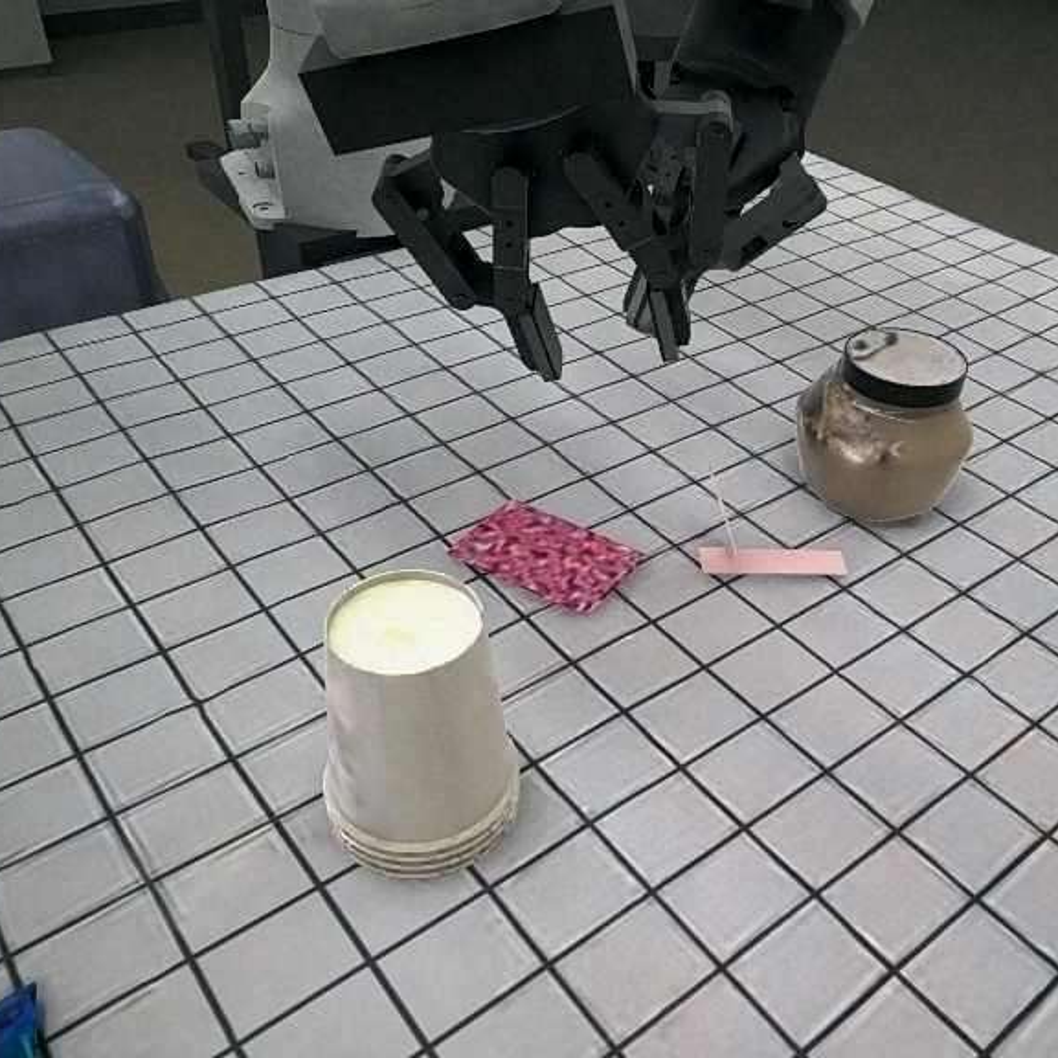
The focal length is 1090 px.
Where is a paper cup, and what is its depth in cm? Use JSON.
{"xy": [438, 871], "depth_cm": 39.9}
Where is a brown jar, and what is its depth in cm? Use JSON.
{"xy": [836, 443], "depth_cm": 56.5}
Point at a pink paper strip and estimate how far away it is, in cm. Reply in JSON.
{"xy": [777, 562], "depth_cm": 55.5}
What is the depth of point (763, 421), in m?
0.671
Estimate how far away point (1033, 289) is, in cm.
85.4
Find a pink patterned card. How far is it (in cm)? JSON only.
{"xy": [491, 546], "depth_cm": 55.2}
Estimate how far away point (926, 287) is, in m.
0.846
